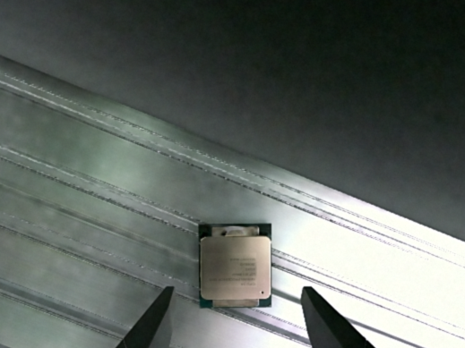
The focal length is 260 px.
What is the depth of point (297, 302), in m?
0.16
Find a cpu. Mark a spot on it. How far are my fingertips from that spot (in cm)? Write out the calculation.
Where the fingertips would meet: at (238, 293), depth ≈ 12.8 cm
Cpu: at (225, 284), depth ≈ 15.6 cm
Forward = object depth - fingertip depth = 15.6 - 12.8 = 2.8 cm
Right of the fingertips ≈ -0.6 cm
Down from the fingertips ≈ 0.5 cm
Distance = sqrt(forward^2 + right^2 + down^2) = sqrt(2.8^2 + (-0.6)^2 + 0.5^2) = 2.9 cm
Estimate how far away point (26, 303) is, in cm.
16.3
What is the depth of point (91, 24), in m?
0.06
